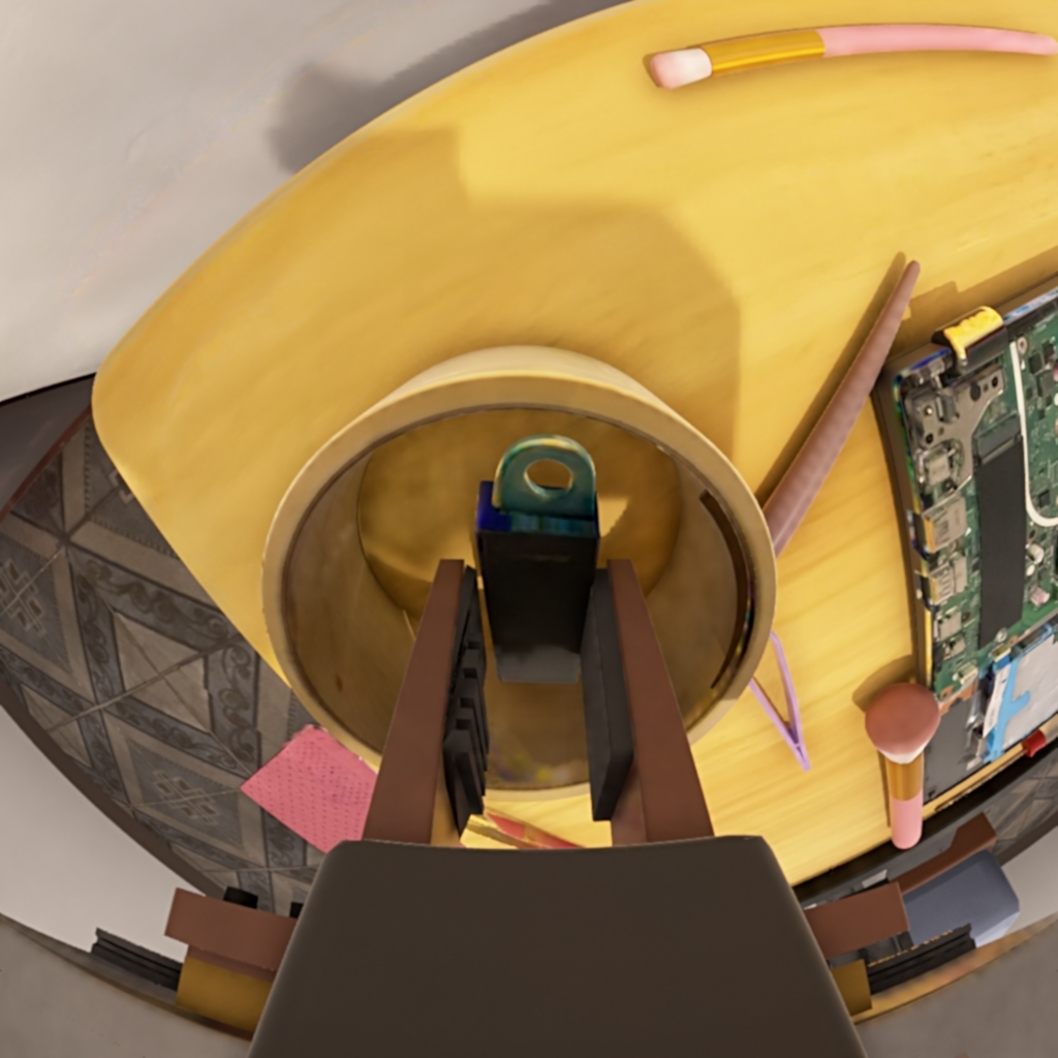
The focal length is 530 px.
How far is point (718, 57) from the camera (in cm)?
7.4
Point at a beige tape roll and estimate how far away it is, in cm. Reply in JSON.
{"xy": [362, 656], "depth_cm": 11.2}
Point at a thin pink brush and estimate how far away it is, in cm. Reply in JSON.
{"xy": [661, 64], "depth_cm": 7.6}
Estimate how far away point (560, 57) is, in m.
0.082
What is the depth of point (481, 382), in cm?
6.8
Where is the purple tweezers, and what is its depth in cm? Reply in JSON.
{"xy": [792, 736], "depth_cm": 16.0}
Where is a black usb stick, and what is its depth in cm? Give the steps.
Location: (539, 556)
Edges: (478, 558), (597, 558)
Apparent size = 597 - 478 = 119 px
Physical size ≈ 1.8 cm
Depth = focal length · physical size / apparent size = 530 · 1.8 / 119 = 8.0 cm
